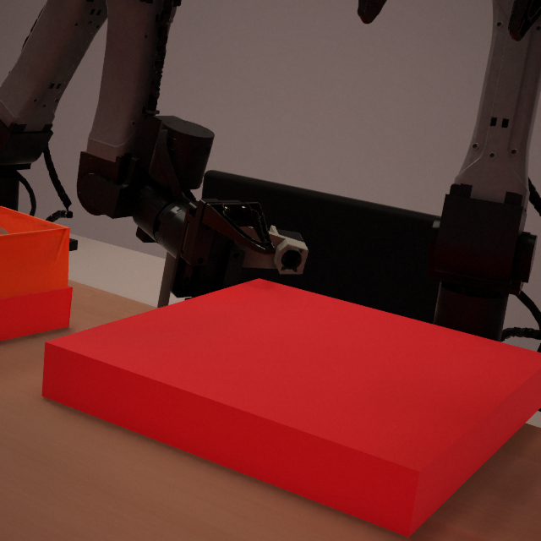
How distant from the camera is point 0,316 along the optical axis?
2.586ft

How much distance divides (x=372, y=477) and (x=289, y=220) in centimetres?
92.5

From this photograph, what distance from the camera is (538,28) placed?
80.9 centimetres

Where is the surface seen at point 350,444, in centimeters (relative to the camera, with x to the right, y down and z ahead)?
(4.8, 10.3, 57.0)

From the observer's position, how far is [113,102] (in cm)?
101.4

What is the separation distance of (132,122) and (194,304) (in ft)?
0.92

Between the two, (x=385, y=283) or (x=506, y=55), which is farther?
(x=385, y=283)

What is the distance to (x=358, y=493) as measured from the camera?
0.57 m

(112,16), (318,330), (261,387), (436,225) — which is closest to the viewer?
(261,387)

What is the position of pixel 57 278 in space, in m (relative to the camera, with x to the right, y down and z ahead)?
(-0.185, 0.007, 0.829)

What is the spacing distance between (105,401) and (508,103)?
0.42 metres

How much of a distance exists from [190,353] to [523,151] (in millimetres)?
337

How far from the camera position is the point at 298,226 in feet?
4.78

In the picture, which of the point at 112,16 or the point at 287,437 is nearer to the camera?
the point at 287,437

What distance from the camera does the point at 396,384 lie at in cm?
68.1

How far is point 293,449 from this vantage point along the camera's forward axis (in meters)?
0.59

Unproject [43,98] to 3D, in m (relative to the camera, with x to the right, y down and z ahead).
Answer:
(-0.259, -0.197, 1.095)

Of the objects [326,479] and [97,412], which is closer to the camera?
[326,479]

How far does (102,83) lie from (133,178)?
0.352 feet

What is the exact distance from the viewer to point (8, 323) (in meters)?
0.80

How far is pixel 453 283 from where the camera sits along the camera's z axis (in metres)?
0.86

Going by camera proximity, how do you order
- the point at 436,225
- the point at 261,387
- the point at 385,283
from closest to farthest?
1. the point at 261,387
2. the point at 436,225
3. the point at 385,283

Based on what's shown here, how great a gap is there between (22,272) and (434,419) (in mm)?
372
